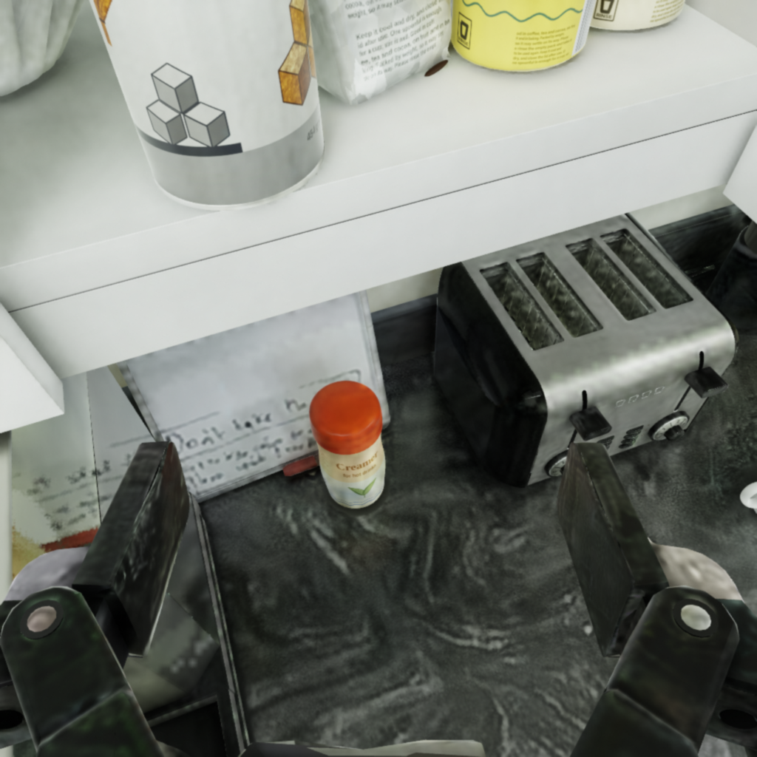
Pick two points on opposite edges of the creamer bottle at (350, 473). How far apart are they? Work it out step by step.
Physical span ≈ 7.1 cm
Edge pixels: (323, 477), (385, 469)
Apparent span = √((385 − 323)² + (477 − 469)²) = 63 px
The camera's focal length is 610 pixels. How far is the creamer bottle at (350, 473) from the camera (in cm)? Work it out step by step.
Depth = focal length × physical span ÷ apparent span = 610 × 7.1 ÷ 63 = 68.7 cm
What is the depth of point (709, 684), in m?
0.083
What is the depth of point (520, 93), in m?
0.298
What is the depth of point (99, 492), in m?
0.387
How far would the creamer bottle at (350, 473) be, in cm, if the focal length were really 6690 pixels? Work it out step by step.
Depth = focal length × physical span ÷ apparent span = 6690 × 7.1 ÷ 63 = 754.0 cm
